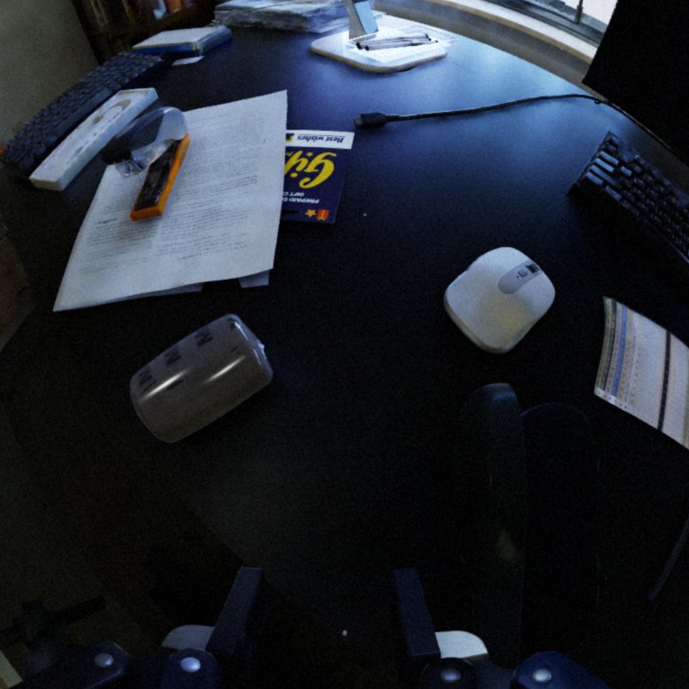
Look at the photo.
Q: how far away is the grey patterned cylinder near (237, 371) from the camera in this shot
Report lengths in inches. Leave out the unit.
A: 7.3
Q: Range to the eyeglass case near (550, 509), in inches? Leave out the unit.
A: 5.8
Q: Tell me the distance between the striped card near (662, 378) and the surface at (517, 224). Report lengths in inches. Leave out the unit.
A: 7.4
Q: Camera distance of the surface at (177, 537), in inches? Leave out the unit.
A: 31.8
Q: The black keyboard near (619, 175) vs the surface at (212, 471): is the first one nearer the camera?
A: no
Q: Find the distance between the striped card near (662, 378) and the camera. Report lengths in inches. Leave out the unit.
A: 8.5
